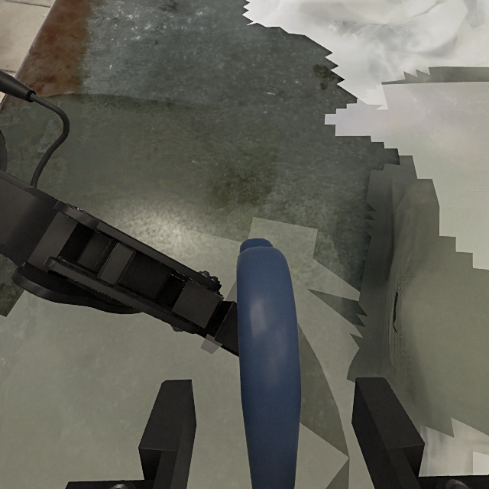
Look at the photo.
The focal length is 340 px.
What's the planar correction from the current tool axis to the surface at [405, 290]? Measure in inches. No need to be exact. It's 4 inches right and 2 inches down in the gripper's frame.
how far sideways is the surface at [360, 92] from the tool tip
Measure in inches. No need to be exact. Approximately 5 inches right.
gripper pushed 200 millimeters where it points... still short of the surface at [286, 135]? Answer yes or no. Yes
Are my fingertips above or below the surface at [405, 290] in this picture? The fingertips appear below the surface at [405, 290] in the picture.
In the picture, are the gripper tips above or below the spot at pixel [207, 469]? The gripper tips appear above the spot at pixel [207, 469] in the picture.
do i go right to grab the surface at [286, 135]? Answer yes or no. Yes
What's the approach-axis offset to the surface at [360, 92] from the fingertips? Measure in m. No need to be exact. About 0.36 meters along the axis.
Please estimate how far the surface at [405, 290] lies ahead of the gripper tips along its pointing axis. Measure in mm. The surface at [405, 290]: 153 millimeters.
